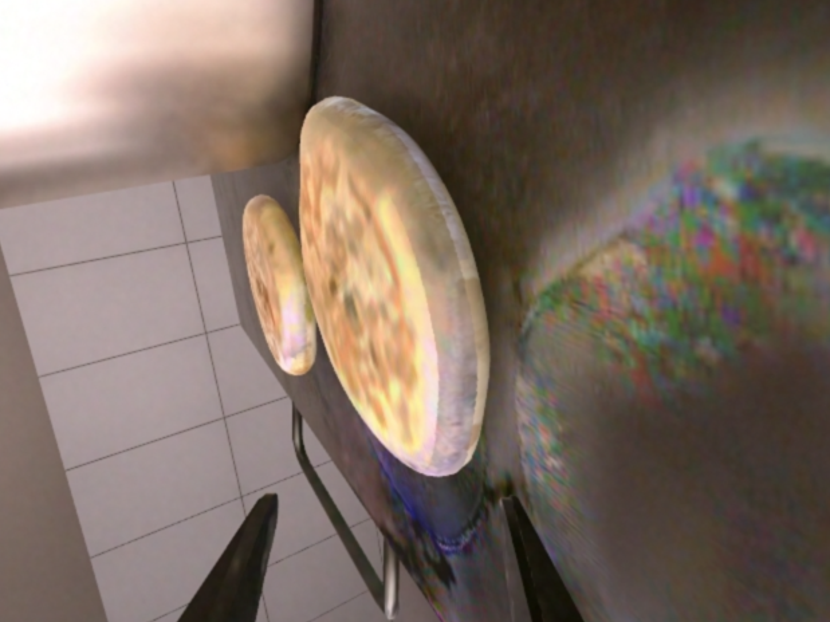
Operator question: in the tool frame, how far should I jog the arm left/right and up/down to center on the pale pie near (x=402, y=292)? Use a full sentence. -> The in-plane displacement from the gripper axis to the pale pie near (x=402, y=292) amounts to 0.2 cm to the right and 1.9 cm up.
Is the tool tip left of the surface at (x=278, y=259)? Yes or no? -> No.
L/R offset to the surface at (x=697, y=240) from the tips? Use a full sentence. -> To line the gripper up with the surface at (x=697, y=240), it needs to move 5.2 cm to the right.
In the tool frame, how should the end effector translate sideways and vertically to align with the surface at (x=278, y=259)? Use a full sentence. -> The alignment correction needed for the surface at (x=278, y=259) in the gripper's frame is 7.4 cm to the left and 4.5 cm down.
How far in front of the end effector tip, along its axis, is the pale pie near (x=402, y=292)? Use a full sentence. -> For the fingertips to be even with the pale pie near (x=402, y=292), the arm must advance 4.9 cm.
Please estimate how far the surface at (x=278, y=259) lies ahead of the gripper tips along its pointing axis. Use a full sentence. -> Projected onto the approach axis, the distance from the fingertips to the surface at (x=278, y=259) comes to 19.9 cm.
